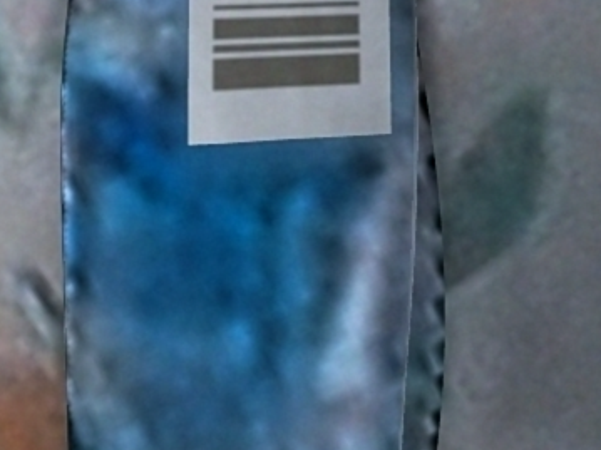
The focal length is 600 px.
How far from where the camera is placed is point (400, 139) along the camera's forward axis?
0.283 feet

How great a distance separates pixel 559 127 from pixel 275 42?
0.054m

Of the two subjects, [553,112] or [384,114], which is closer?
[384,114]

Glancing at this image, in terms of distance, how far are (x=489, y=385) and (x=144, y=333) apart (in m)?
0.059

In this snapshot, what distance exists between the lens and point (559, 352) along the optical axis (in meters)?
0.101

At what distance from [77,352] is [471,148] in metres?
0.073

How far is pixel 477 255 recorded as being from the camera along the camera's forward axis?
0.104 metres

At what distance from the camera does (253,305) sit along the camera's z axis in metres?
0.082

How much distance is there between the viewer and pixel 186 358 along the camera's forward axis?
0.264 ft

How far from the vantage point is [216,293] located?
0.082m

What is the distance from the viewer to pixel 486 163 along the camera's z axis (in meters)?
0.107

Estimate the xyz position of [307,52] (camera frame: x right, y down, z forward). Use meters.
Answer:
(0.001, -0.024, 0.088)

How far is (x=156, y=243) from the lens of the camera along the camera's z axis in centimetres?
8.3

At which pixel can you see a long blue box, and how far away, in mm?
[195, 196], 84 mm

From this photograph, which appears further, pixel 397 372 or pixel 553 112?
pixel 553 112

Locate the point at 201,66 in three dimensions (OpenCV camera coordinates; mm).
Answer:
(-14, -22, 87)

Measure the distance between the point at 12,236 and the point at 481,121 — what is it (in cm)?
8.4
